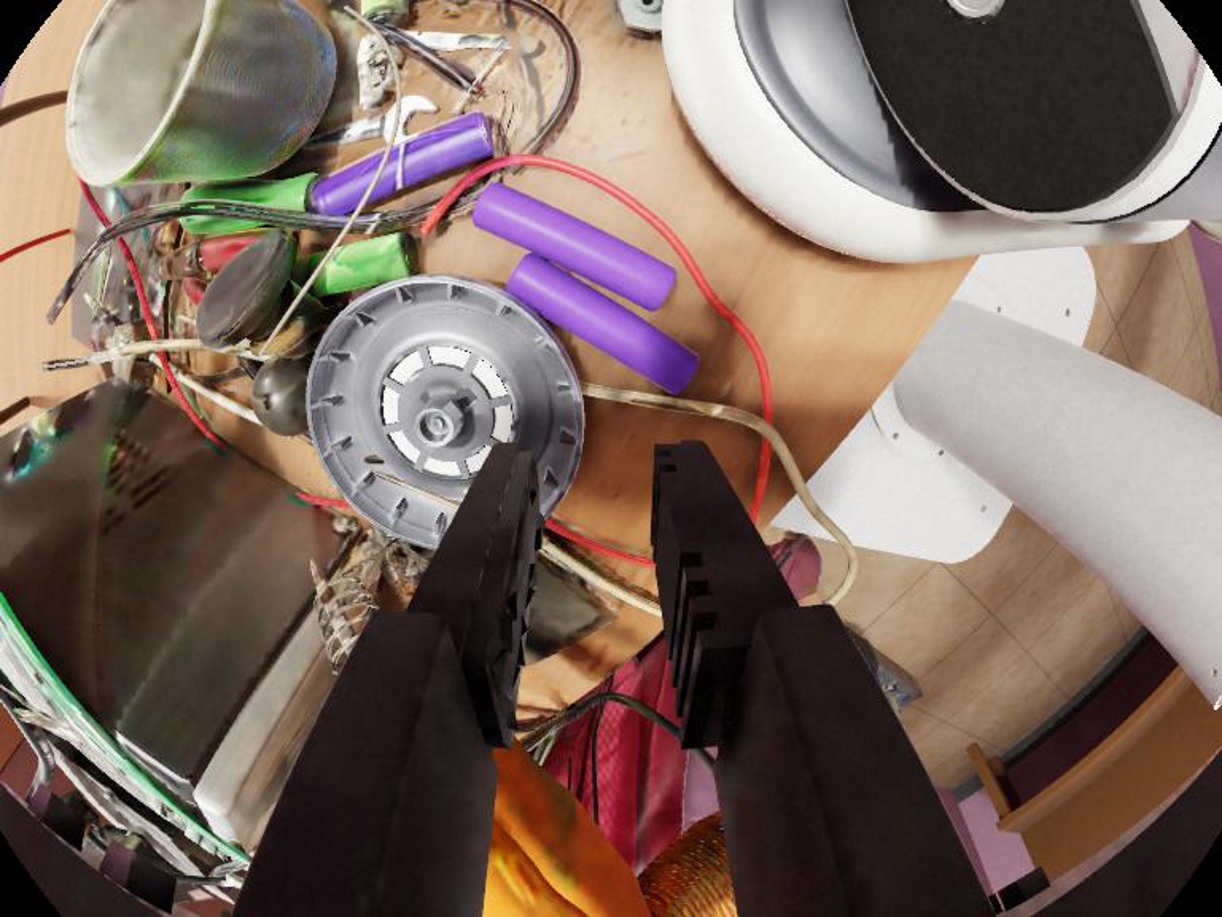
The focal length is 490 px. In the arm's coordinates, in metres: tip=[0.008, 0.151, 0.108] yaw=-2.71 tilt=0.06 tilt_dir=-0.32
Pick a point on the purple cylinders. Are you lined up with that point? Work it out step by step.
Purple cylinders: at (616, 263)
Spot straight below the gripper: (611, 350)
Offset right in the picture ≈ 0.001 m
Offset up in the picture ≈ 0.028 m
Picture right, in the arm's axes = (cos(yaw), sin(yaw)) = (cos(-2.71), sin(-2.71)) = (-0.908, -0.418)
Picture up, in the arm's axes = (-sin(yaw), cos(yaw)) = (0.418, -0.908)
Move = offset right × picture right + offset up × picture up = 0.001 × (-0.908, -0.418) + 0.028 × (0.418, -0.908) = (0.011, -0.026) m
New position = tip + move = (0.008, 0.151) + (0.011, -0.026) = (0.019, 0.125) m
Length of the move = √(0.011² + (-0.026)²) = 0.028 m
Lined up (within 0.02 m)? 0.028 ≥ 0.02, so no
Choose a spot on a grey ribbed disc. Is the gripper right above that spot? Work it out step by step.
Grey ribbed disc: at (443, 395)
Spot straight below the gripper: (611, 350)
Offset right in the picture ≈ -0.060 m
Offset up in the picture ≈ -0.015 m
Picture right, in the arm's axes = (cos(yaw), sin(yaw)) = (cos(-2.71), sin(-2.71)) = (-0.908, -0.418)
Picture up, in the arm's axes = (-sin(yaw), cos(yaw)) = (0.418, -0.908)
Move = offset right × picture right + offset up × picture up = -0.060 × (-0.908, -0.418) + (-0.015) × (0.418, -0.908) = (0.048, 0.039) m
New position = tip + move = (0.008, 0.151) + (0.048, 0.039) = (0.056, 0.190) m
Length of the move = √(0.048² + 0.039²) = 0.062 m
Lined up (within 0.02 m)? 0.062 ≥ 0.02, so no
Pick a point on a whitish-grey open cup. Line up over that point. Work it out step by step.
Whitish-grey open cup: at (250, 75)
Spot straight below the gripper: (611, 350)
Offset right in the picture ≈ -0.102 m
Offset up in the picture ≈ 0.098 m
Picture right, in the arm's axes = (cos(yaw), sin(yaw)) = (cos(-2.71), sin(-2.71)) = (-0.908, -0.418)
Picture up, in the arm's axes = (-sin(yaw), cos(yaw)) = (0.418, -0.908)
Move = offset right × picture right + offset up × picture up = -0.102 × (-0.908, -0.418) + 0.098 × (0.418, -0.908) = (0.134, -0.046) m
New position = tip + move = (0.008, 0.151) + (0.134, -0.046) = (0.142, 0.105) m
Length of the move = √(0.134² + (-0.046)²) = 0.142 m
Lined up before moving (within 0.02 m)? 0.142 ≥ 0.02, so no
